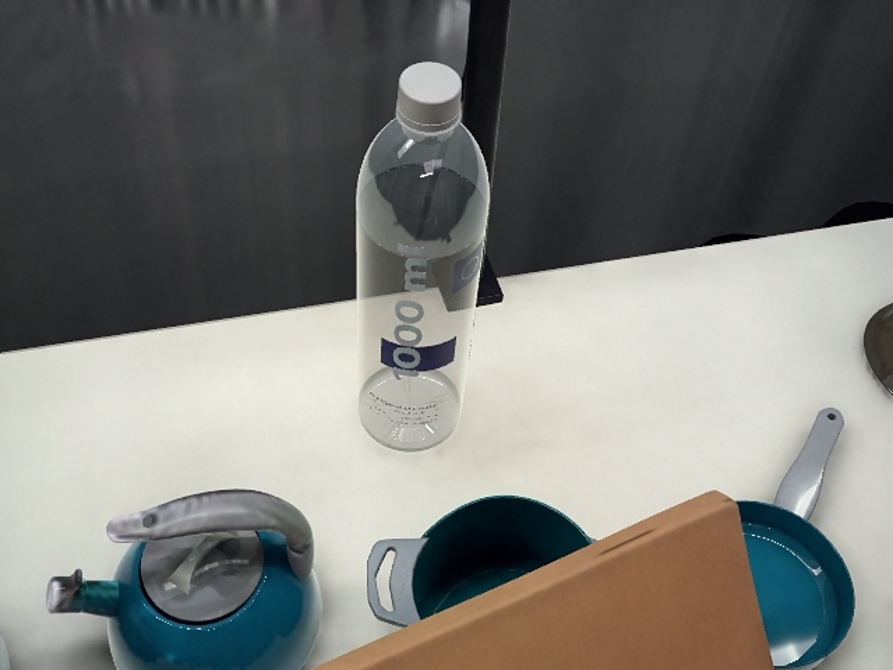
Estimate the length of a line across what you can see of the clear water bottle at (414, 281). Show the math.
Real size ≈ 7.0 cm
Endpoints: (357, 281), (478, 281)
Size in the image = 478 − 357 = 121 px
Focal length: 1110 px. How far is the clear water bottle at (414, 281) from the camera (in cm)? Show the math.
Depth = focal length × real size / size in the image = 1110 × 7.0 / 121 = 64.2 cm
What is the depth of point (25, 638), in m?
0.665
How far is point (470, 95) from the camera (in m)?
0.712
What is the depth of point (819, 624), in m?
0.699
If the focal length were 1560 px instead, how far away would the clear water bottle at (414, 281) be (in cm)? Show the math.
Depth = focal length × real size / size in the image = 1560 × 7.0 / 121 = 90.2 cm
